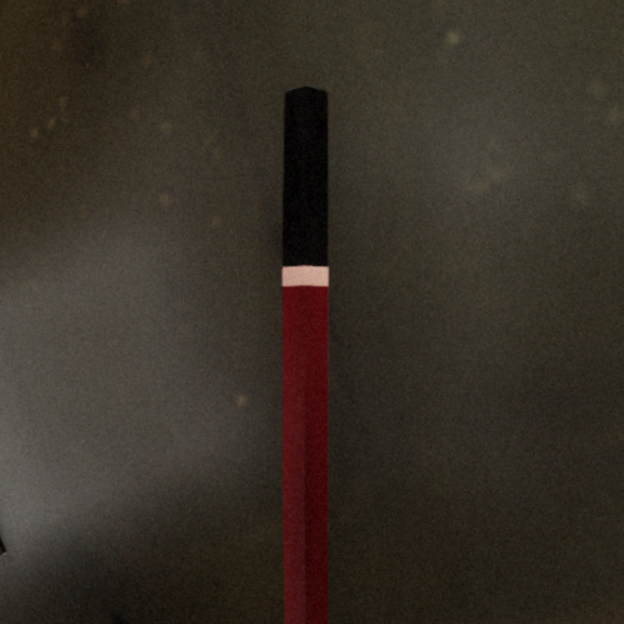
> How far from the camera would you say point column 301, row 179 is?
0.095 m
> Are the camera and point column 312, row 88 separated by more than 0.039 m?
Yes
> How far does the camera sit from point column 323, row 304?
0.096 m
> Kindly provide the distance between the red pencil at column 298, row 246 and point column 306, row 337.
0.014 m
